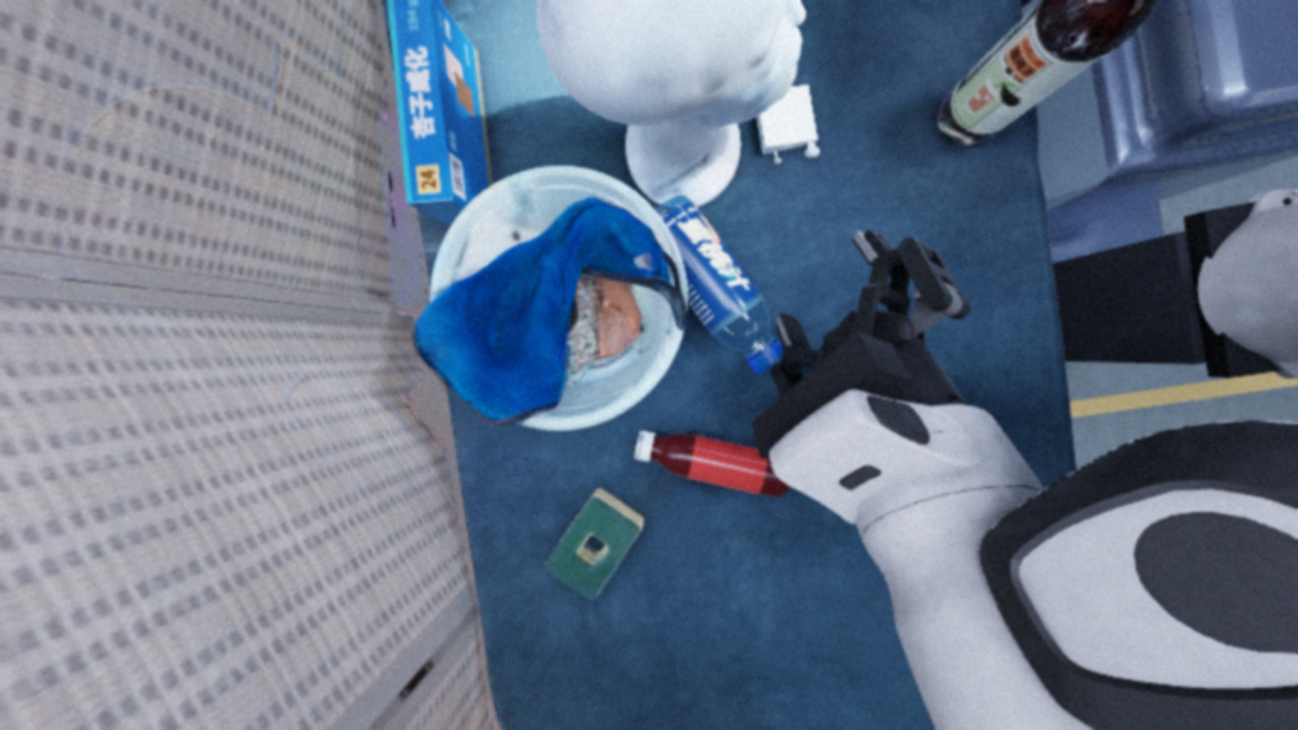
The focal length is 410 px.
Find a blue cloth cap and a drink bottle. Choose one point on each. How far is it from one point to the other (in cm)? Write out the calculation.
Blue cloth cap: at (531, 286), depth ≈ 41.7 cm
Drink bottle: at (1004, 78), depth ≈ 35.3 cm
Difference in the image plane ≈ 45.5 cm
Depth difference = 41.7 - 35.3 = 6.4 cm
Distance = sqrt(difference in the image plane^2 + depth difference^2) = sqrt(45.5^2 + 6.4^2) = 45.9 cm
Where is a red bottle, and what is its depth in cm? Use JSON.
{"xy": [708, 467], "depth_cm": 43.8}
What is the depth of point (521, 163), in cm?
50.0
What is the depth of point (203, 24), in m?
0.424
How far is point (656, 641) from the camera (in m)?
0.500
